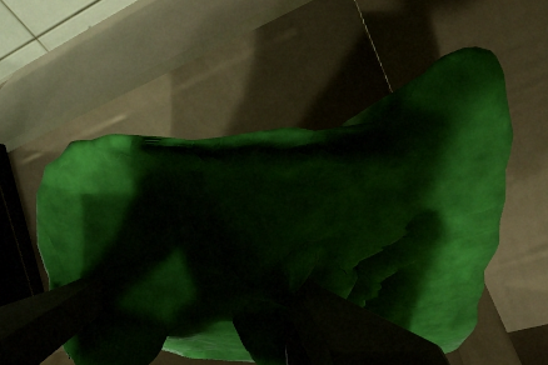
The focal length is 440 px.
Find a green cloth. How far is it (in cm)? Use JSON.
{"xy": [309, 205], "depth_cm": 9.8}
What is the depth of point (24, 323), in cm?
8.4
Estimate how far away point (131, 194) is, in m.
0.106
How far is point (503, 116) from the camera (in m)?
0.086
